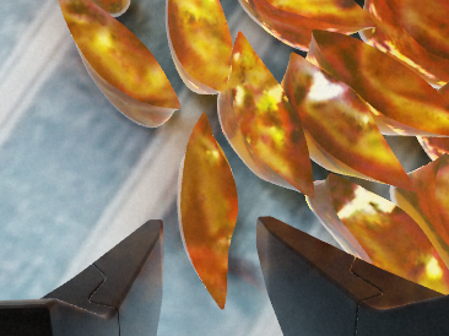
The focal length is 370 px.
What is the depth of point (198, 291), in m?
0.15
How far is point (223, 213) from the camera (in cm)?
12.9
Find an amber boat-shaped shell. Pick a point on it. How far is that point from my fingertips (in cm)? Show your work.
Where the fingertips would meet: pixel (209, 236), depth ≈ 11.0 cm
Amber boat-shaped shell: pixel (204, 238), depth ≈ 12.9 cm
Ahead = object depth − fingertip depth = 12.9 − 11.0 = 1.9 cm
Right of the fingertips ≈ 0.0 cm
Down from the fingertips ≈ 0.6 cm
Distance = √(ahead² + right² + down²) = √(1.9² + 0.0² + 0.6²) = 2.0 cm
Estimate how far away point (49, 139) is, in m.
0.16
